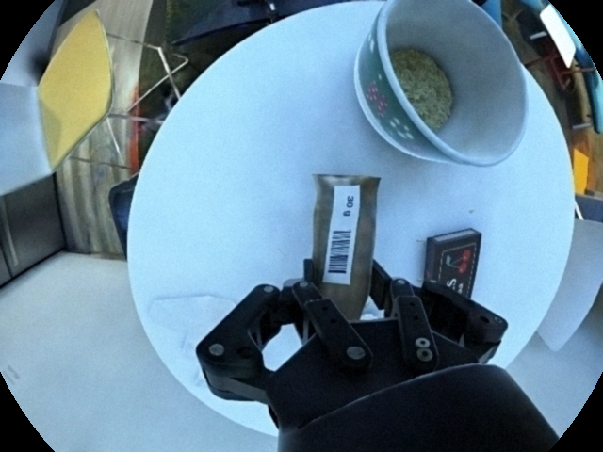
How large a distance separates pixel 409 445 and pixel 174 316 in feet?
0.888

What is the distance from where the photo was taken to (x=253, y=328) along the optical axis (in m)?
0.091

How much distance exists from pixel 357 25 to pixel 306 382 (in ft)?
0.821

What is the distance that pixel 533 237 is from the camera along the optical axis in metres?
0.215

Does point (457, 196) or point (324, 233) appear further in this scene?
point (457, 196)

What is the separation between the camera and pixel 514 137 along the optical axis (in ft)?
0.317

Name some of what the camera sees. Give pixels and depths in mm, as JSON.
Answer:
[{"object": "seat", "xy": [80, 90], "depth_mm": 363}]

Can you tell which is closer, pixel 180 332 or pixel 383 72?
pixel 383 72

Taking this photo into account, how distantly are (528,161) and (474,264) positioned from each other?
0.528 ft

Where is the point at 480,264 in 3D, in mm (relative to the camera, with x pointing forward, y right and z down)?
(221, 221, 47)

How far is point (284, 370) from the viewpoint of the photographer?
66 millimetres

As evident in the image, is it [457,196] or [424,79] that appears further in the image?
[457,196]

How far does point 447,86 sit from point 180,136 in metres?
0.241

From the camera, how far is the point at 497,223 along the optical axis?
8.13 inches

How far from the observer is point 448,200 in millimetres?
197

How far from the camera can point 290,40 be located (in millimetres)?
153

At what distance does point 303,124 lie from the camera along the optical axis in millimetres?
176

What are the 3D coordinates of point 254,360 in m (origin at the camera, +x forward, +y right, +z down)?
(0.069, -0.016, 0.046)
